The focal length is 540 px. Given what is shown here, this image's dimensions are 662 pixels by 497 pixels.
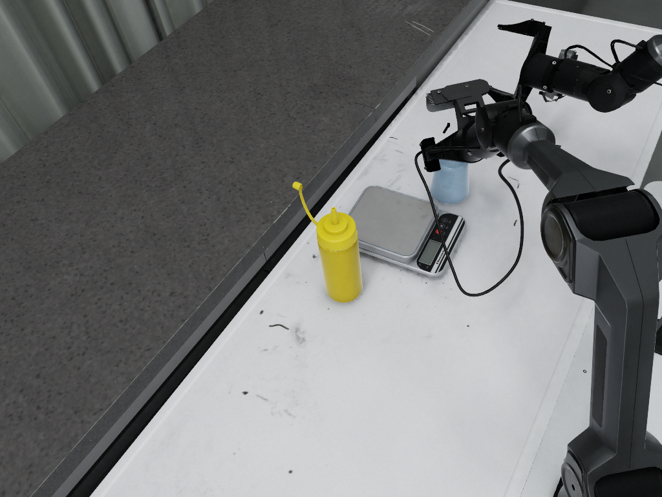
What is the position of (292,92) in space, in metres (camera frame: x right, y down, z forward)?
(-0.081, -0.327, 1.143)

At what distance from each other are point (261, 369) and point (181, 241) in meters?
0.254

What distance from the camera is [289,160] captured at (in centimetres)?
101.4

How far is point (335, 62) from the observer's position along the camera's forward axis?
1198 millimetres

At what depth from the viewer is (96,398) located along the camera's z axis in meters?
0.749

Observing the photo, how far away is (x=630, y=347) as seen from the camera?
0.501 meters

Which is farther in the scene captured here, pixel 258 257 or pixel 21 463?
pixel 258 257

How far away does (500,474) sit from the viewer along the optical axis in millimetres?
729

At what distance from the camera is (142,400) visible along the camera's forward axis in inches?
32.47

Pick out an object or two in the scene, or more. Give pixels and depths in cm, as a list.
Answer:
- yellow squeeze bottle cap (344, 232): 79.9 cm

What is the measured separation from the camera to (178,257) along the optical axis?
892 mm

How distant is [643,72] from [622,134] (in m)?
0.335

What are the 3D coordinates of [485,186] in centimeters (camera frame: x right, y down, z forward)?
(30.0, -12.0, 105.5)

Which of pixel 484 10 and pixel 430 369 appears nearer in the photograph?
pixel 430 369

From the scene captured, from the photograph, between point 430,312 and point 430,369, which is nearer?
point 430,369

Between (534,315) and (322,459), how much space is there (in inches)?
15.86

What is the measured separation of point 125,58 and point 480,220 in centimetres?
91.4

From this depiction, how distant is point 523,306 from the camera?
88.3 cm
